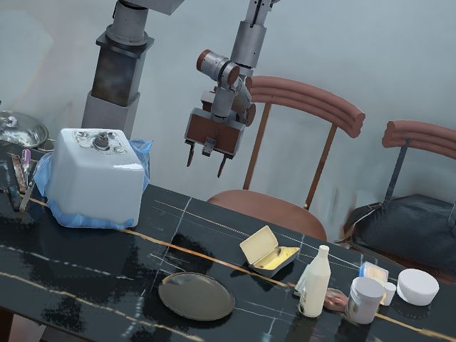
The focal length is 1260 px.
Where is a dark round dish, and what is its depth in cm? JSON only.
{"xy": [192, 291], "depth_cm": 332.2}
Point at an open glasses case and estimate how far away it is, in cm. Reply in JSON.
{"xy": [264, 246], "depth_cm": 361.9}
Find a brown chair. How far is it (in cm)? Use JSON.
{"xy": [275, 90], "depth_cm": 436.8}
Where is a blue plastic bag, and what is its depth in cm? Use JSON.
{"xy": [73, 221], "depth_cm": 349.0}
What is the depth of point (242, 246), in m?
3.55
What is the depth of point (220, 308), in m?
3.31
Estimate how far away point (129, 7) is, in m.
3.96
